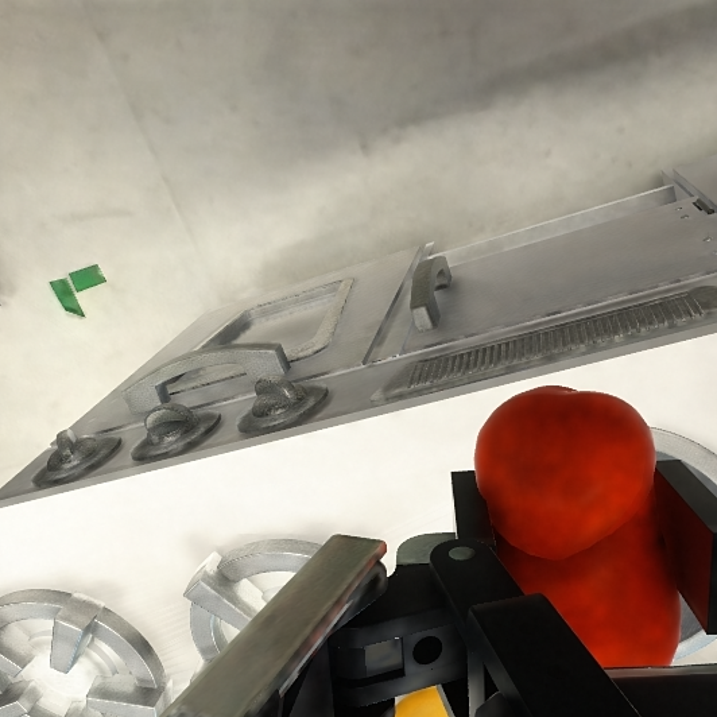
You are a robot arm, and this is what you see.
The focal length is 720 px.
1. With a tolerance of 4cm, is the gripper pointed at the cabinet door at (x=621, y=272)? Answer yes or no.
no
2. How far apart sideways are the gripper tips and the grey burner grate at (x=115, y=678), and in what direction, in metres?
0.231m left
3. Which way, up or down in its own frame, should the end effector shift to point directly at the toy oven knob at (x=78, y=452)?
down
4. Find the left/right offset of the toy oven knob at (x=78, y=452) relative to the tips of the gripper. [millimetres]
253mm left
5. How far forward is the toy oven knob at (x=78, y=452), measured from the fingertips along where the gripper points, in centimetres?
27.4cm
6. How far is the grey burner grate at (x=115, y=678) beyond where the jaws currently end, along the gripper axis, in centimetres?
23.7cm
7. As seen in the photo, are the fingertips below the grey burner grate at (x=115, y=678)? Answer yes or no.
no
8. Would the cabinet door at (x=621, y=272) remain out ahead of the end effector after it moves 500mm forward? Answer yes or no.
no
